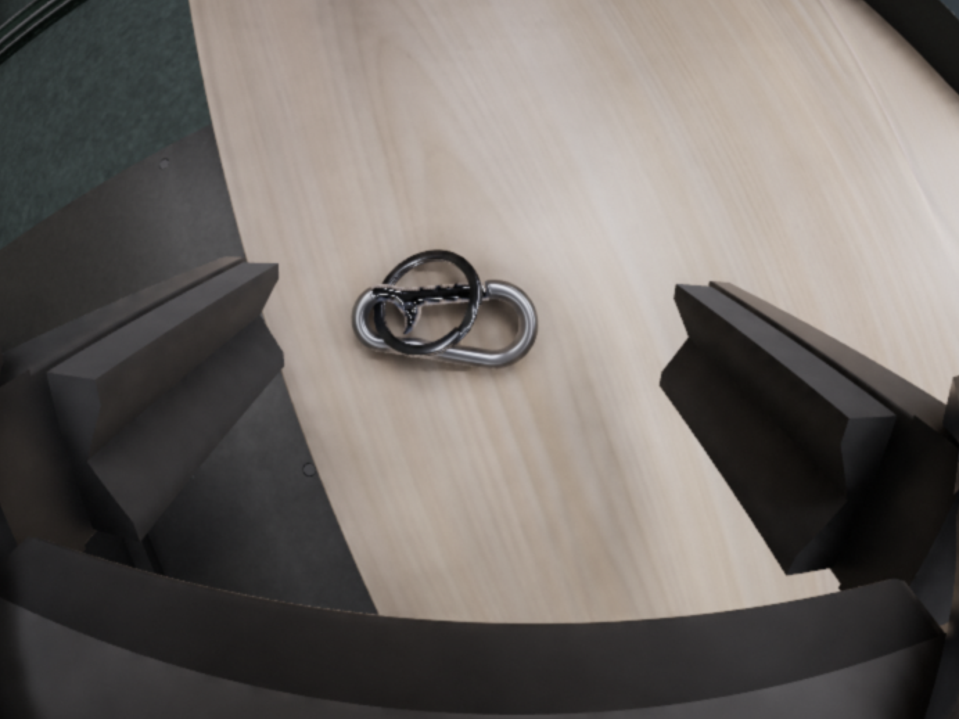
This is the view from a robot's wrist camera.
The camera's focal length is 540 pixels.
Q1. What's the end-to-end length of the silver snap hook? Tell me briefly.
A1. It measures roughly 0.046 m.

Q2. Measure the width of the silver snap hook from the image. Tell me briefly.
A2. 0.028 m or so.

